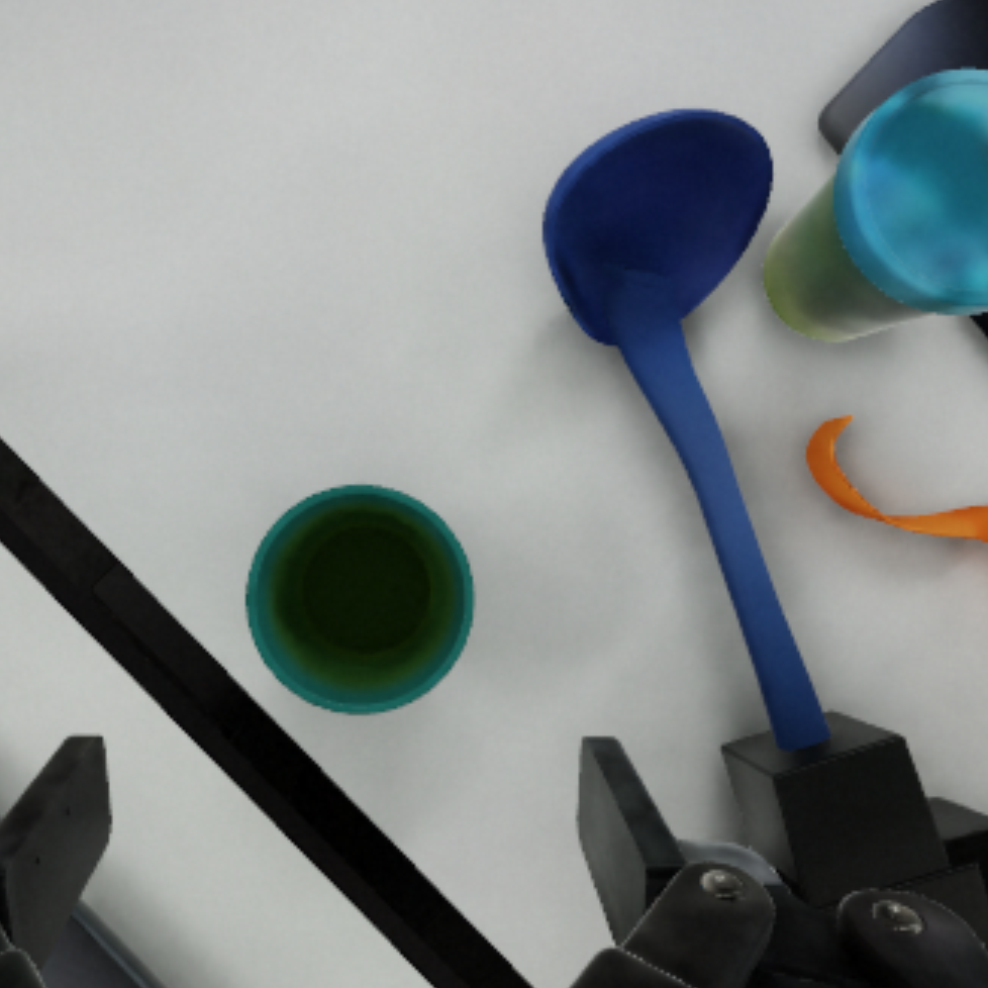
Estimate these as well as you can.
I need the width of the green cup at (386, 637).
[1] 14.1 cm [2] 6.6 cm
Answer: 2
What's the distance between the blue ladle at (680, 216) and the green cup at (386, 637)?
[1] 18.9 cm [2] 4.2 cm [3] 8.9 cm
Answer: 1
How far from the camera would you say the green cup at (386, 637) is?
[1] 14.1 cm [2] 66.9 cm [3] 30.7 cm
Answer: 3
